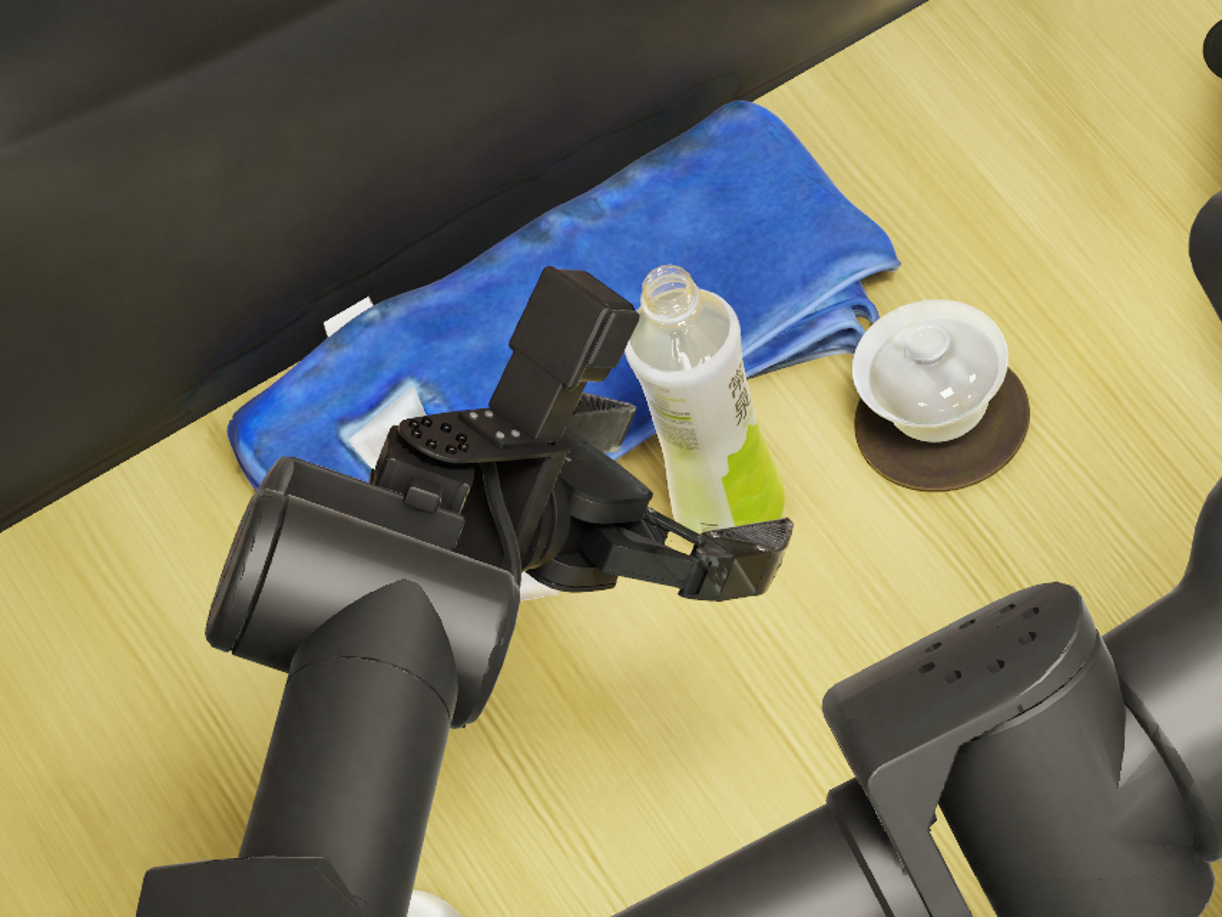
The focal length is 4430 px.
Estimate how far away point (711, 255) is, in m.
2.58
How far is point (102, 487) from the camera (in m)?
2.60
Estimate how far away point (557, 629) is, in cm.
248.9
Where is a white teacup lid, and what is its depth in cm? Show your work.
Pixel: (953, 356)
Opposite edges: (869, 369), (998, 369)
Span in the image = 998 - 869 = 129 px
Actual span ≈ 7.2 cm
Distance = focal length × actual span / span in the image = 4430 × 7.2 / 129 = 247.3 cm
